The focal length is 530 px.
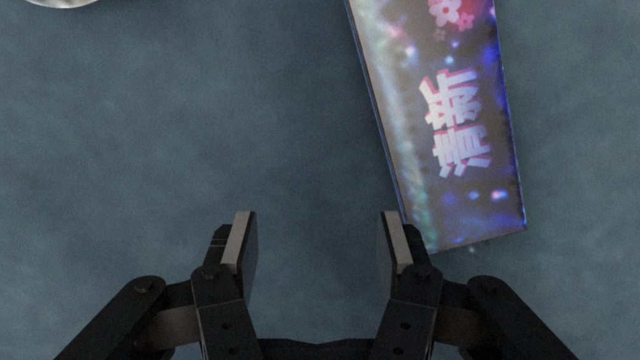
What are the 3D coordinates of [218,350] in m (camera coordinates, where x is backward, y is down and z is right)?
(-0.124, 0.040, -0.024)

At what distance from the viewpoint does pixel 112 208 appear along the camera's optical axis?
272mm

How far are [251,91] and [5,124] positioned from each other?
117mm

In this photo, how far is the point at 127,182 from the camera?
0.869ft

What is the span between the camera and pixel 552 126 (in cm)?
25.4

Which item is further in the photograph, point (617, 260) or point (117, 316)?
point (617, 260)

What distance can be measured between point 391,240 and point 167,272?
0.517ft

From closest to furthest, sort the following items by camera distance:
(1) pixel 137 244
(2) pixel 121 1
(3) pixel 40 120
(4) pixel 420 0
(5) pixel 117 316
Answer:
(5) pixel 117 316 → (4) pixel 420 0 → (2) pixel 121 1 → (3) pixel 40 120 → (1) pixel 137 244

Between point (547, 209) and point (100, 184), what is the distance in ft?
0.743

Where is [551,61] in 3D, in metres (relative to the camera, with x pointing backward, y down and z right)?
(-0.240, -0.053, 0.104)

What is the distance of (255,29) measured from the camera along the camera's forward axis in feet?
0.760

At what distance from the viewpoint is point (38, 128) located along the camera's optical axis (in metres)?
0.251

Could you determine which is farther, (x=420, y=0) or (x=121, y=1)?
(x=121, y=1)

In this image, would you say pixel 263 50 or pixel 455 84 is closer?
pixel 455 84

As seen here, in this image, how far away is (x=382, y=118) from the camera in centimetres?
21.1

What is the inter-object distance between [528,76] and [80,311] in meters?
0.267

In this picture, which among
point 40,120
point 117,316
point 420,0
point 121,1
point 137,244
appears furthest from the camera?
point 137,244

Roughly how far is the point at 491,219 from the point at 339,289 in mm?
101

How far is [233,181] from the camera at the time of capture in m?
0.265

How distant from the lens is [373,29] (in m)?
0.195

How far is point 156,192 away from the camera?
0.878ft

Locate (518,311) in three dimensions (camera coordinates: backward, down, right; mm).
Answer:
(-144, 35, 53)

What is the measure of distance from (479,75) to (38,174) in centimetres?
21.1
